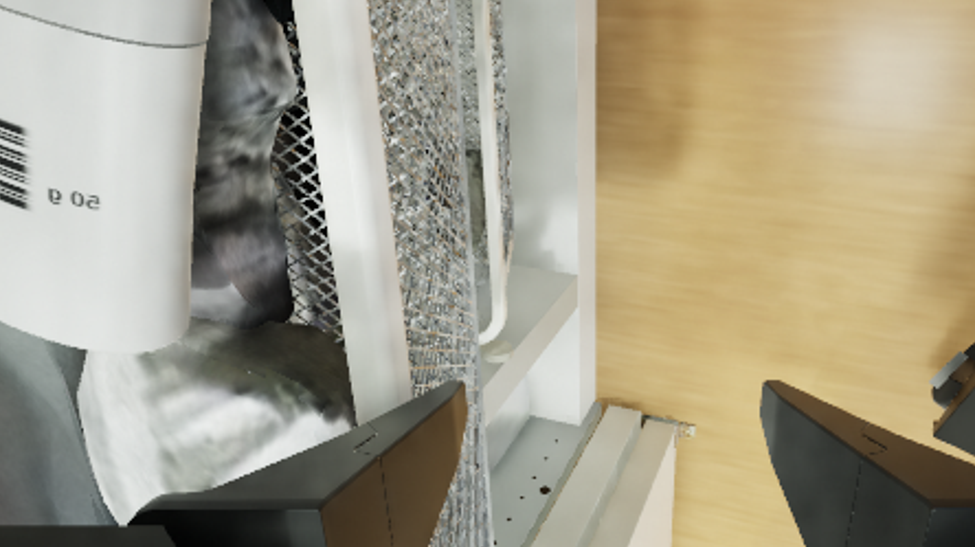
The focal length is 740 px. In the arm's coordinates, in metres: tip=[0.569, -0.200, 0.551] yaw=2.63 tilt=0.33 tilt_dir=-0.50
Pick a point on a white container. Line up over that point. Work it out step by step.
White container: at (93, 58)
Spot straight below the gripper: (807, 43)
Gap right in the picture ≈ -0.115 m
Gap up in the picture ≈ 0.076 m (measured parallel to the ground, though from here the point appears below the landing spot)
Picture right, in the arm's axes = (cos(yaw), sin(yaw)) = (cos(2.63), sin(2.63)) = (-0.872, 0.490)
Picture up, in the arm's axes = (-sin(yaw), cos(yaw)) = (-0.490, -0.872)
Move = gap right × picture right + gap up × picture up = -0.115 × (-0.872, 0.490) + 0.076 × (-0.490, -0.872) = (0.063, -0.123) m
Goal = tip + move = (0.569, -0.200) + (0.063, -0.123) = (0.632, -0.323) m
Length of the move = √(0.063² + (-0.123)²) = 0.138 m
Lined up already (within 0.02 m)? 0.138 ≥ 0.02, so no
